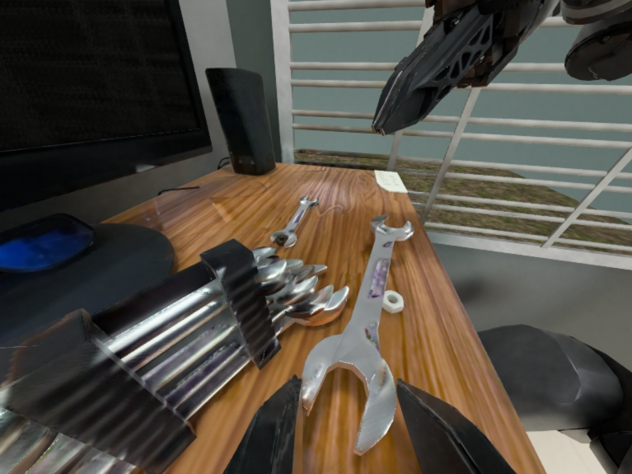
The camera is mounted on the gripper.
The real-world distance between the black speaker @ (238, 88) and the white flat block @ (385, 182) is approximately 29.4 centimeters.
Of the two, the white nut @ (398, 299) and point (208, 71), the one nearest the camera is the white nut @ (398, 299).
The camera's distance to the black speaker @ (238, 88) comes out to 29.6 centimeters.
